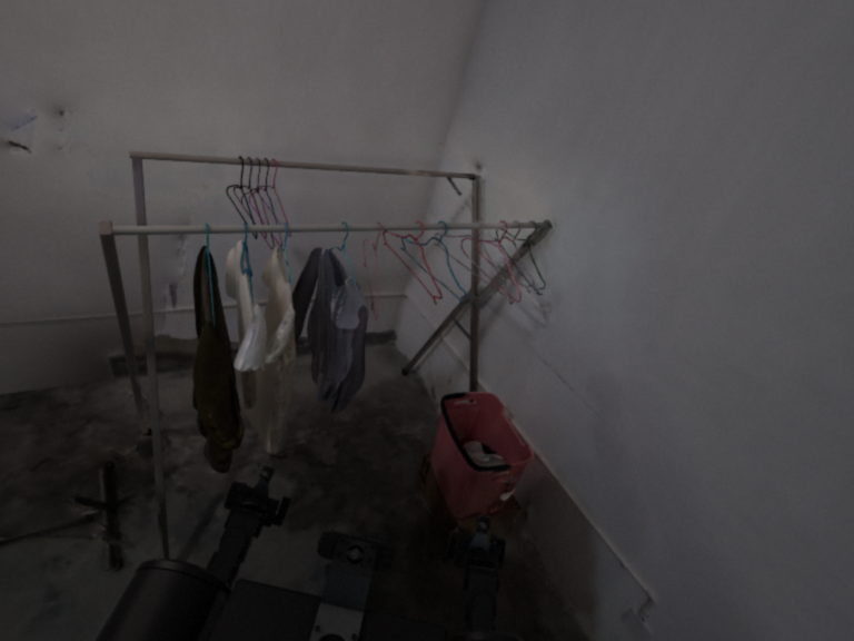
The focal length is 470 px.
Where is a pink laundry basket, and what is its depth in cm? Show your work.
Pixel: (477, 482)
Edge pixels: (448, 394), (503, 504)
Size in the image = sqrt((503 - 448)^2 + (504 - 394)^2) = 123 px
True size: about 50.1 cm
Depth = focal length * true size / size in the image = 470 * 50.1 / 123 = 191.4 cm
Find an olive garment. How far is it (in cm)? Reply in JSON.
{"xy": [219, 382], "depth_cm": 121.1}
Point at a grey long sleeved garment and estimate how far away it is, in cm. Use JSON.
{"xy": [343, 308], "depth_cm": 138.0}
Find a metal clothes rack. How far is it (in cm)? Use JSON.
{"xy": [146, 288], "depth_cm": 149.2}
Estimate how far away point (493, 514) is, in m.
1.966
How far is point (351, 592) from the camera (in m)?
0.556
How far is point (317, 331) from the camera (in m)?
1.632
